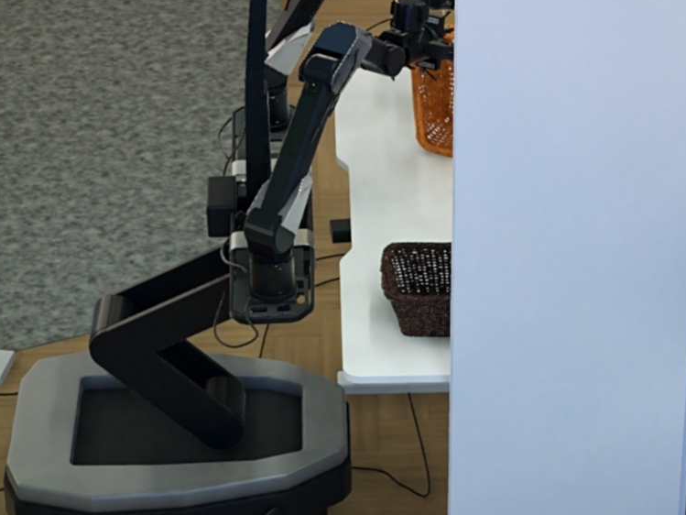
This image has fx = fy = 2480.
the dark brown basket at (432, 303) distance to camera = 4.4 meters
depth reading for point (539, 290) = 4.2 meters
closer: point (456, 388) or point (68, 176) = point (456, 388)
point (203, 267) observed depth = 5.0 meters
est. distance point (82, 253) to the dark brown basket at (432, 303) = 2.0 meters
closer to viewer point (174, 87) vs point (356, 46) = point (356, 46)
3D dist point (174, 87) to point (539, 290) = 2.9 meters
